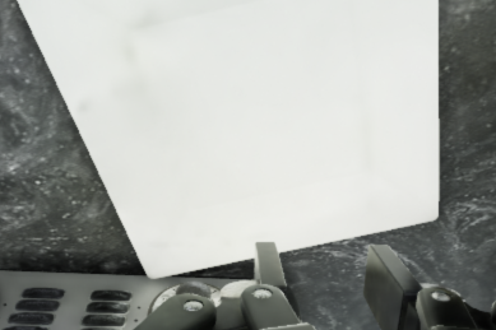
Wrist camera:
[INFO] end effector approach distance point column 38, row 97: 3.9 inches
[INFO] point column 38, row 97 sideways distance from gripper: left 5.3 inches
